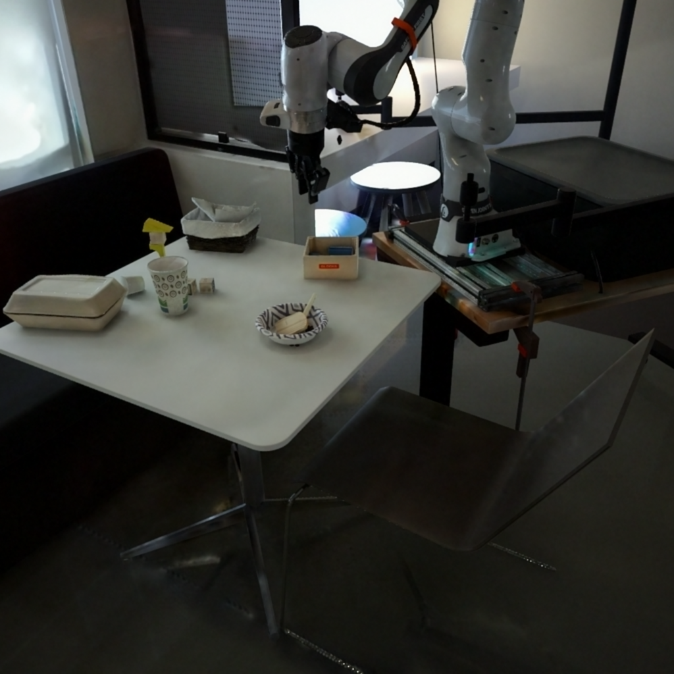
Of the paper towel near (233, 217) and the white takeout box near (29, 307), the shallower in depth is the white takeout box.
The distance of the paper towel near (233, 217) from the white takeout box near (29, 307) is about 0.57 meters.
Seen from the camera, the white paper cup near (172, 303) lies at a depth of 1.44 meters.
In terms of distance to the camera, between the surface at (212, 318) and the basket near (199, 226) the larger belongs to the basket near (199, 226).
Between the surface at (572, 505) and the wooden box near (334, 263), the distance is 1.03 meters.
The distance between the camera and the wooden box near (334, 263) comes out to 1.59 meters.
